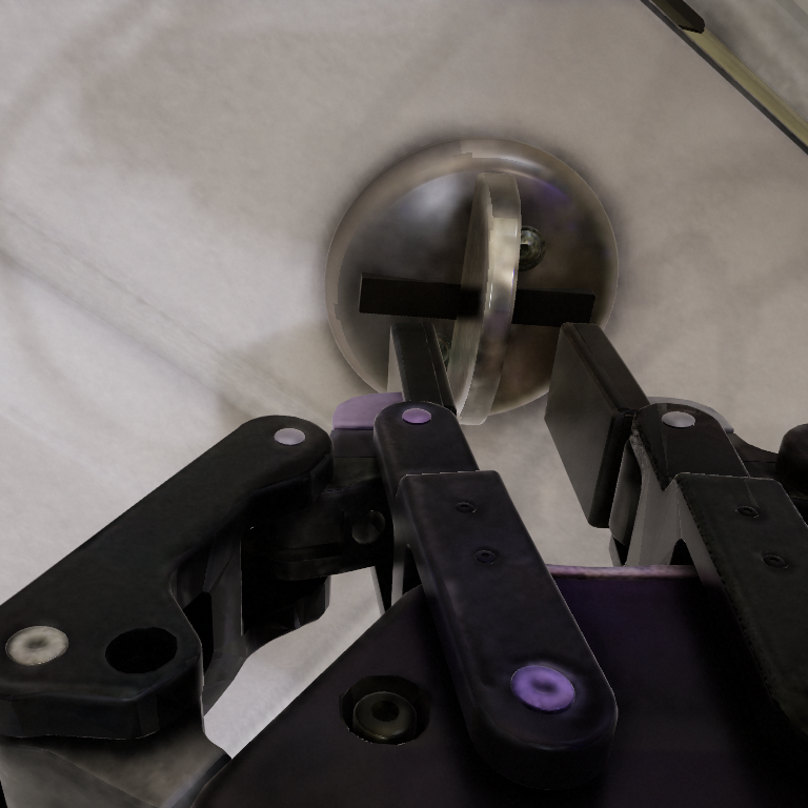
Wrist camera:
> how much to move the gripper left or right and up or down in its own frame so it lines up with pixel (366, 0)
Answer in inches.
left: 0.9 in, up: 2.6 in
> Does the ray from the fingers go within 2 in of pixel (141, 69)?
no
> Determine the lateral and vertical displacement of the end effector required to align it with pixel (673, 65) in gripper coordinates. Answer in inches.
right: 1.4 in, up: 2.1 in
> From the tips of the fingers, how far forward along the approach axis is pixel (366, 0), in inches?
1.2 in
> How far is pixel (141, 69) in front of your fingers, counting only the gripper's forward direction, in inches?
1.2 in
